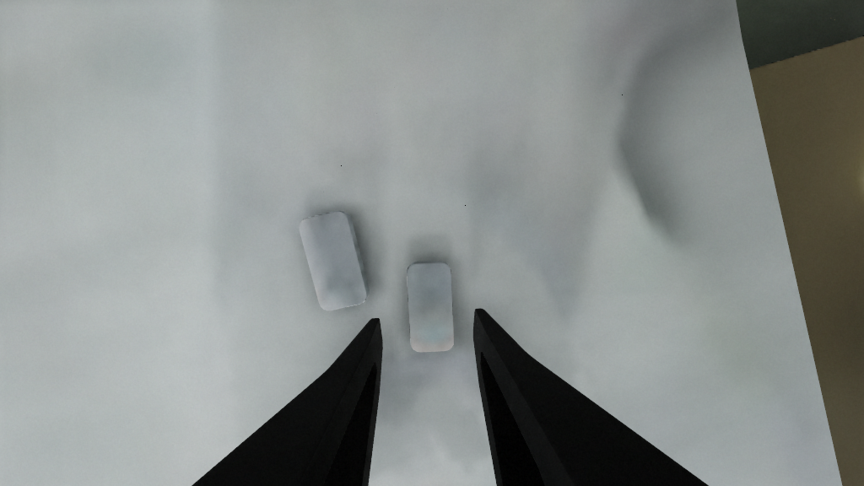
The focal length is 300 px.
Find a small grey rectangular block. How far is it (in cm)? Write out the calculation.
Position in the image: (422, 293)
Opposite edges: (428, 260), (432, 351)
Apparent size = sqrt((432 - 428)^2 + (351 - 260)^2) = 91 px
Actual size: about 3.6 cm
Depth = focal length * actual size / apparent size = 300 * 3.6 / 91 = 11.9 cm
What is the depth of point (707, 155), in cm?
11.8
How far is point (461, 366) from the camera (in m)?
0.125
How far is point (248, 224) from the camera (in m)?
0.119
